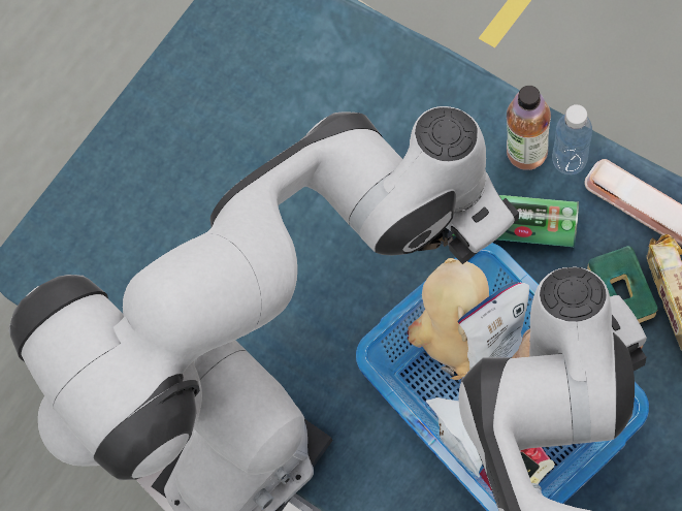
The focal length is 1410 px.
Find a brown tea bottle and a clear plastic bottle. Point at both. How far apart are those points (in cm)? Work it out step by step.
Brown tea bottle: pixel (525, 155), depth ≈ 209.5 cm
Clear plastic bottle: pixel (567, 150), depth ≈ 205.0 cm
Difference in the image plane ≈ 5.8 cm
Depth difference = 209.5 − 205.0 = 4.5 cm
Distance = √(difference in the image plane² + depth difference²) = √(5.8² + 4.5²) = 7.3 cm
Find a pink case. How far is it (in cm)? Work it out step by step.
Pixel: (641, 203)
Opposite edges: (638, 221), (657, 190)
Apparent size = √((657 − 638)² + (221 − 190)²) = 36 px
Actual size ≈ 5.5 cm
Depth = focal length × actual size ÷ apparent size = 1410 × 5.5 ÷ 36 = 215.4 cm
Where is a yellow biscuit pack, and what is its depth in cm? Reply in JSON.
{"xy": [663, 254], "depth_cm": 203.0}
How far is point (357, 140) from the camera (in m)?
1.584
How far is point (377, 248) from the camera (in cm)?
157.8
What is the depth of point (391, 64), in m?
2.234
